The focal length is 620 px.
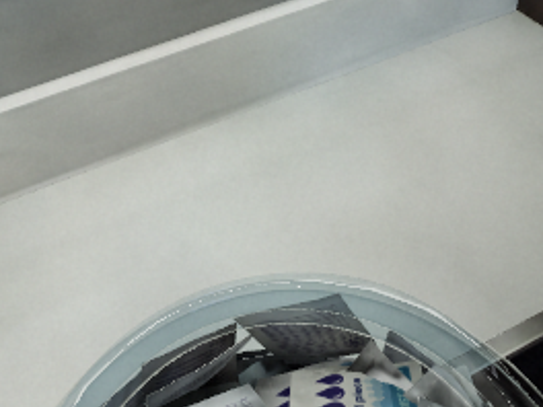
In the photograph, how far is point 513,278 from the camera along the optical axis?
51.3 centimetres

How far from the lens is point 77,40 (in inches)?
21.99

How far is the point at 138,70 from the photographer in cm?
58.8

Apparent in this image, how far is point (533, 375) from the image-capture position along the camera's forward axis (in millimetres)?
507

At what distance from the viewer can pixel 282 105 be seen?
2.217 feet

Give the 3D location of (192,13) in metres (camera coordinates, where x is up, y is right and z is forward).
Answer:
(0.189, -0.079, 0.593)

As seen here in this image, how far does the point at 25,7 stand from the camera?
51.6cm

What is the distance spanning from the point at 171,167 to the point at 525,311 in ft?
1.153

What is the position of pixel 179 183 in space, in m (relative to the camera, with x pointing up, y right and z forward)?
(0.022, -0.092, 0.611)

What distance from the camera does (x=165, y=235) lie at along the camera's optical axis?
0.570 m

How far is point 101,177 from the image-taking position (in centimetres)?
62.6
